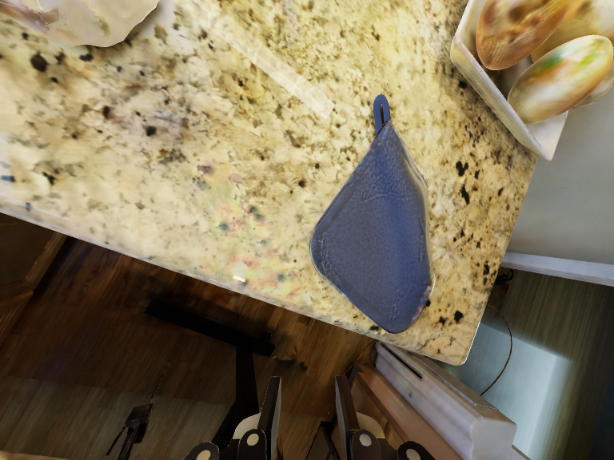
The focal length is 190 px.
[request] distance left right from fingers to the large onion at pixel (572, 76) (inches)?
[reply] right 12.1
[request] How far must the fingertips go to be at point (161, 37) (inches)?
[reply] 11.3
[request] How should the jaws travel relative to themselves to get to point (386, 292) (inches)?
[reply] right 3.9; up 1.4; forward 4.3
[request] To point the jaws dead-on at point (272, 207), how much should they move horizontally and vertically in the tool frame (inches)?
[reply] left 1.4; up 5.3
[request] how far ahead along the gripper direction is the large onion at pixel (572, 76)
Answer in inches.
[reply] 3.2
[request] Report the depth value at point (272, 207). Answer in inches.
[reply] 7.4
